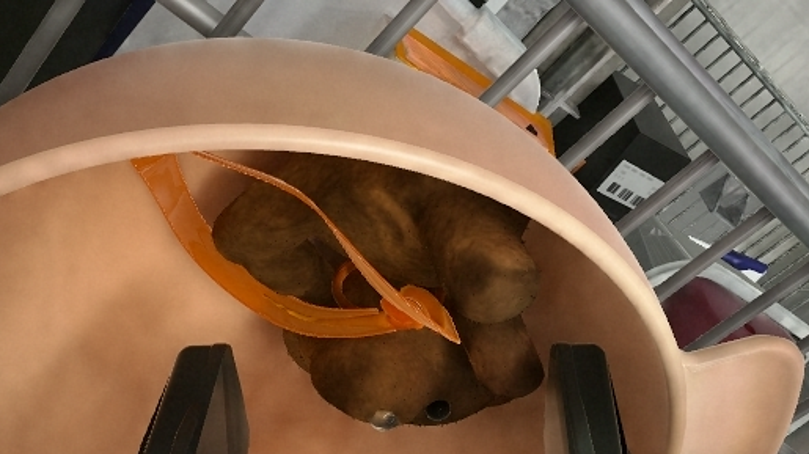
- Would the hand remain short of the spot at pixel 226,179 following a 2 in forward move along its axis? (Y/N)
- N.
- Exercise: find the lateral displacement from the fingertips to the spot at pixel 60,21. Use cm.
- Approximately 5.0 cm to the left.
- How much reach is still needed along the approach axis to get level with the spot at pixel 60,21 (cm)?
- The spot at pixel 60,21: 3.2 cm.
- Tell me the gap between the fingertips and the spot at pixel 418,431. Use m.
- I estimate 0.050 m.
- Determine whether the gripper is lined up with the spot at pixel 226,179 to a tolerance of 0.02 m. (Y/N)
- N.
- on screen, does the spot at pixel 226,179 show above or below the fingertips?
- In the camera image, the spot at pixel 226,179 is above the fingertips.
